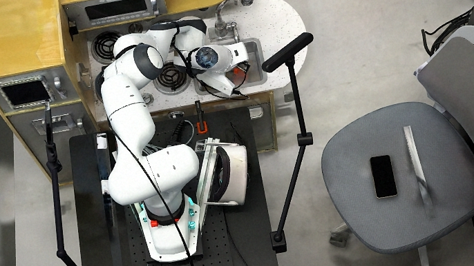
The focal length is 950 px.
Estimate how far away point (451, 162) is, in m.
3.176
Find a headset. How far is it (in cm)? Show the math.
Pixel: (233, 178)
Edge pixels: (225, 205), (227, 143)
Apparent span = sqrt((227 - 225)**2 + (205 - 143)**2) = 62 px
Physical span ~ 19.2 cm
Depth = focal length * physical span / apparent span = 950 * 19.2 / 62 = 294.2 cm
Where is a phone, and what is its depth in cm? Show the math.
Pixel: (380, 170)
Edge pixels: (379, 155), (387, 197)
Apparent span = sqrt((387 - 379)**2 + (197 - 155)**2) = 43 px
Physical span ~ 14.8 cm
Depth = focal length * physical span / apparent span = 950 * 14.8 / 43 = 327.0 cm
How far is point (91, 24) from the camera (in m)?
3.107
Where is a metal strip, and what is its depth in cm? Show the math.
Pixel: (426, 196)
Edge pixels: (406, 126), (431, 218)
Apparent span = sqrt((431 - 406)**2 + (218 - 126)**2) = 95 px
Physical span ~ 33.3 cm
Depth = focal length * physical span / apparent span = 950 * 33.3 / 95 = 333.0 cm
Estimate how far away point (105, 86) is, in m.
2.607
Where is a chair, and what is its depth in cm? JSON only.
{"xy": [433, 147], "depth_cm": 320.3}
